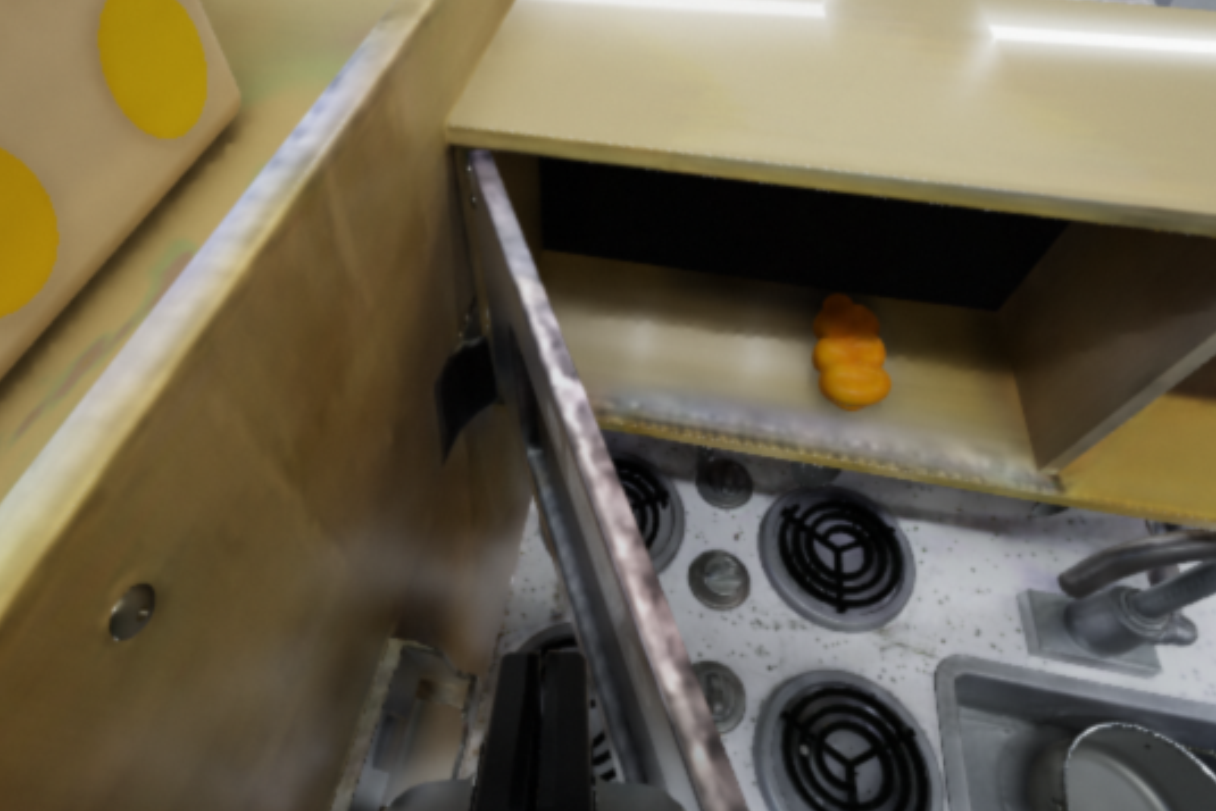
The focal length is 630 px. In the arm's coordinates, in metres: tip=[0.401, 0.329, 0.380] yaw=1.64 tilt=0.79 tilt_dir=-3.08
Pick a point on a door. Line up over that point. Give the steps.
Door: pixel (621, 589)
Where the gripper would land: (560, 805)
Error right in the picture ~ 0.017 m
Error up in the picture ~ 0.028 m
Picture right, in the arm's axes = (cos(yaw), sin(yaw)) = (cos(1.64), sin(1.64)) = (-0.069, 0.998)
Picture up, in the arm's axes = (-sin(yaw), cos(yaw)) = (-0.998, -0.069)
Move = error right * picture right + error up * picture up = 0.017 * (-0.069, 0.998) + 0.028 * (-0.998, -0.069) = (-0.029, 0.015) m
New position = tip + move = (0.401, 0.329) + (-0.029, 0.015) = (0.372, 0.344) m
Length of the move = sqrt((-0.029)**2 + 0.015**2) = 0.033 m
Already lined up (within 0.02 m)? 0.033 >= 0.02, so no
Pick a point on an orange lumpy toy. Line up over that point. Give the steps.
Orange lumpy toy: pixel (837, 330)
Where the gripper would land: (560, 805)
Error right in the picture ~ 0.163 m
Error up in the picture ~ 0.225 m
Picture right, in the arm's axes = (cos(yaw), sin(yaw)) = (cos(1.64), sin(1.64)) = (-0.069, 0.998)
Picture up, in the arm's axes = (-sin(yaw), cos(yaw)) = (-0.998, -0.069)
Move = error right * picture right + error up * picture up = 0.163 * (-0.069, 0.998) + 0.225 * (-0.998, -0.069) = (-0.236, 0.147) m
New position = tip + move = (0.401, 0.329) + (-0.236, 0.147) = (0.165, 0.476) m
Length of the move = sqrt((-0.236)**2 + 0.147**2) = 0.278 m
Already lined up (within 0.02 m)? 0.278 >= 0.02, so no
